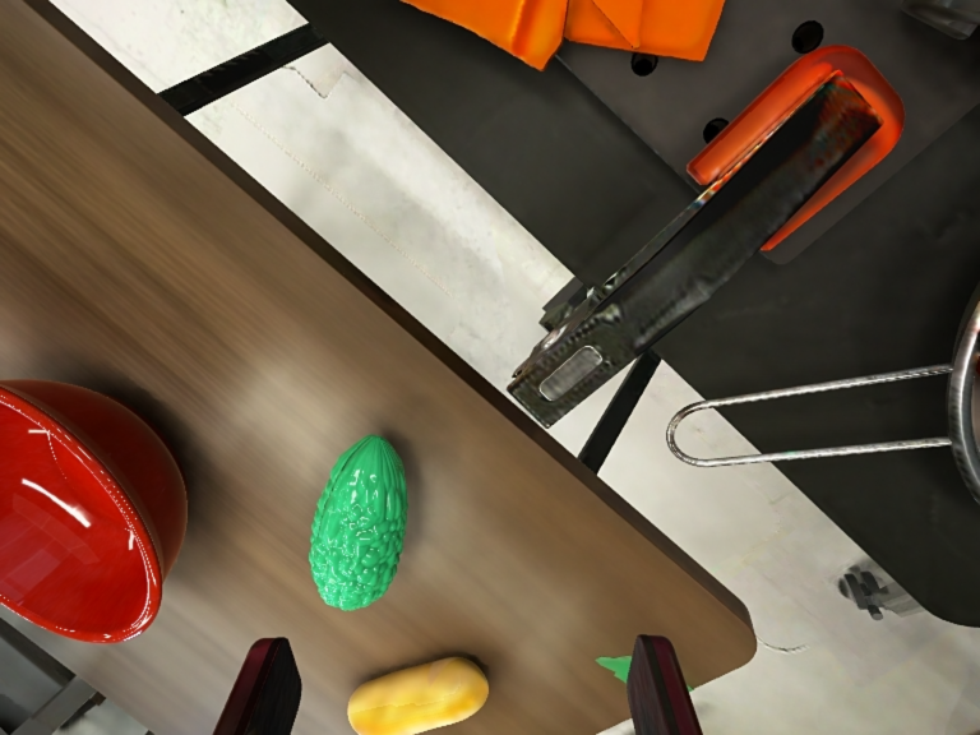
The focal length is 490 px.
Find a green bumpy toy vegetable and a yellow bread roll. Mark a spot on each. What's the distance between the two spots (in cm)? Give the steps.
Green bumpy toy vegetable: at (366, 475), depth ≈ 20.6 cm
Yellow bread roll: at (411, 713), depth ≈ 27.1 cm
Offset across the image ≈ 14.6 cm
Depth offset = 27.1 - 20.6 = 6.5 cm
Distance = √(offset across the image² + depth offset²) = √(14.6² + 6.5²) = 16.0 cm
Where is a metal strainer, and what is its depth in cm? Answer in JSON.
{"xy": [958, 382], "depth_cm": 12.0}
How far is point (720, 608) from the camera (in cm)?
22.4
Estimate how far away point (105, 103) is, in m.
0.205
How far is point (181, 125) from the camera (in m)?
0.208
